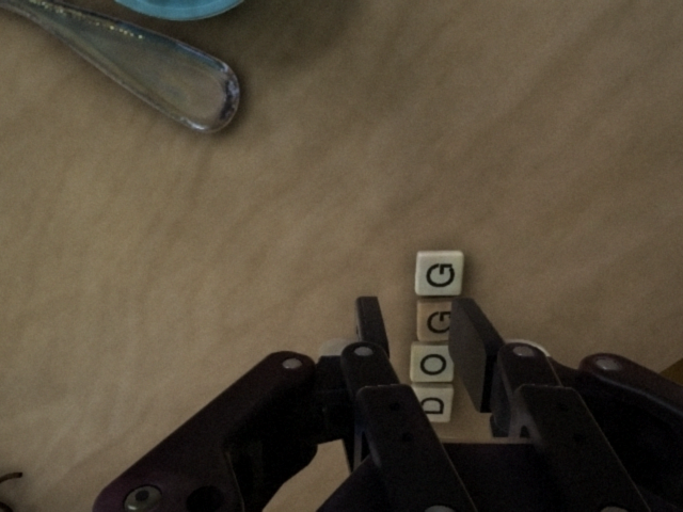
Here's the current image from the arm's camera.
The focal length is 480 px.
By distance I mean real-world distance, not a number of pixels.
**Calculate the distance from the spot at column 229, row 54 to the spot at column 368, row 4. Tell me briefly.**
Roughly 52 millimeters.

**Please estimate how far the spot at column 649, row 213 lies from the spot at column 492, row 232. Tell me briefly.**
Somewhere around 62 millimeters.

**From this vantage point, how far off is the spot at column 492, row 232? Tell me briefly.**
It's roughly 197 millimeters from the lens.

**Let me know the depth of the spot at column 6, row 376. Tell me briefly.**
220 millimeters.

**Estimate how far from the lens the spot at column 229, row 54 is. Tell me briefly.**
Roughly 173 millimeters.

**What's the length of the vector from the spot at column 607, row 411 to the spot at column 344, row 245? Tell me briefly.**
111 millimeters

**So how far away from us is the spot at column 344, row 245 in this picture? Tell me briefly.**
About 199 millimeters from the camera.

**Tell me the distance from the camera to the spot at column 368, row 4. Tell me briefly.**
168 millimeters or so.

